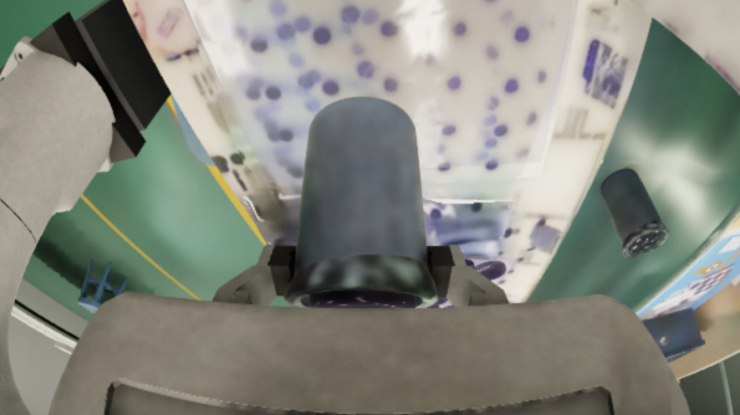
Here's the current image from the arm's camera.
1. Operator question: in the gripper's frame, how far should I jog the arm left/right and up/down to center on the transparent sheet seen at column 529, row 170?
Right by 16.8 cm, down by 3.4 cm
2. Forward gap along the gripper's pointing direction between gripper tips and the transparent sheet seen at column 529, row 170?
18.3 cm
